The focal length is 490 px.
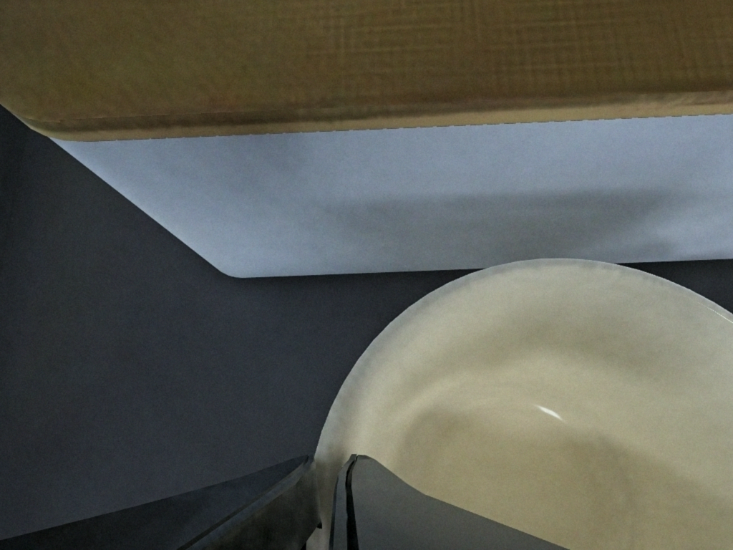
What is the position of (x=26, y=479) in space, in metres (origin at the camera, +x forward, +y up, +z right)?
(0.143, -0.060, -0.100)

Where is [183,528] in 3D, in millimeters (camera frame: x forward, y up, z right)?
(35, -18, -13)

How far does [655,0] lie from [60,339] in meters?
0.17

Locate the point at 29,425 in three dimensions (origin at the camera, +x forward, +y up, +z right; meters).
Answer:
(0.147, -0.046, -0.102)

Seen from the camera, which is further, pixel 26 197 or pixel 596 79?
pixel 26 197

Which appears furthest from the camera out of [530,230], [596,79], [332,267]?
[332,267]

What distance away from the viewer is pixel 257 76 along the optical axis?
0.224 ft

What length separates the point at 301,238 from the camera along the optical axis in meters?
0.12

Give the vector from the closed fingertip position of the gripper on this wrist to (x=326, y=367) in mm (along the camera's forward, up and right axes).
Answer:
(65, 9, -6)

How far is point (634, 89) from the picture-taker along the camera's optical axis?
0.215 feet

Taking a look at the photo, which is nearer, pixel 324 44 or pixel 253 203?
pixel 324 44

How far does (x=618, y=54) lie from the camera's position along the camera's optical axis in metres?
0.07

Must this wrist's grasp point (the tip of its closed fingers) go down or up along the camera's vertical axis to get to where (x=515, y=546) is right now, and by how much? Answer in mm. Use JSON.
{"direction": "up", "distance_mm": 20}

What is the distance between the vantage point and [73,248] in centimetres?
16.1

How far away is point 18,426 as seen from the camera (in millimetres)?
147

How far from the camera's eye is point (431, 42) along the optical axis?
0.07m

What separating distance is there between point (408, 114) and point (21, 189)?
0.16 m

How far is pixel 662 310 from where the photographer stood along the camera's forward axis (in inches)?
3.54

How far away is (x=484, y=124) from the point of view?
71 mm

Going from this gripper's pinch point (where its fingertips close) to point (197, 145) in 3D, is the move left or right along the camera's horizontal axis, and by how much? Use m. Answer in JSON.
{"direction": "left", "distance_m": 0.020}

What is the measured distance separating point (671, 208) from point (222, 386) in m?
0.13

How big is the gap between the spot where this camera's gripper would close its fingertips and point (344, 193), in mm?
54

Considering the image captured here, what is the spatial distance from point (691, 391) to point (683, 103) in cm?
6.3

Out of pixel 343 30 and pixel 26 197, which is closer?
pixel 343 30

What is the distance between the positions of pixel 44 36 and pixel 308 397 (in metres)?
0.11

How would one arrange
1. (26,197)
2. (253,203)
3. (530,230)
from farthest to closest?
(26,197), (530,230), (253,203)

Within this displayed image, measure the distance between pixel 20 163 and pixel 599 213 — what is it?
184 millimetres
